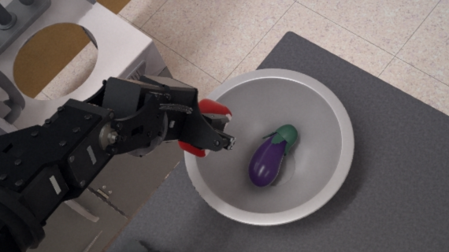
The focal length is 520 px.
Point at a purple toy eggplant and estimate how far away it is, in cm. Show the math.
Position in the image: (268, 158)
Edges: (254, 184), (287, 124)
Apparent size = √((287 - 254)² + (184 - 124)²) = 68 px
Real size ≈ 7.6 cm
Distance = focal length · real size / apparent size = 520 · 7.6 / 68 = 58.1 cm
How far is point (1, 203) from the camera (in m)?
0.274
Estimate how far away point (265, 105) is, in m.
0.584
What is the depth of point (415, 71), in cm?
125.5
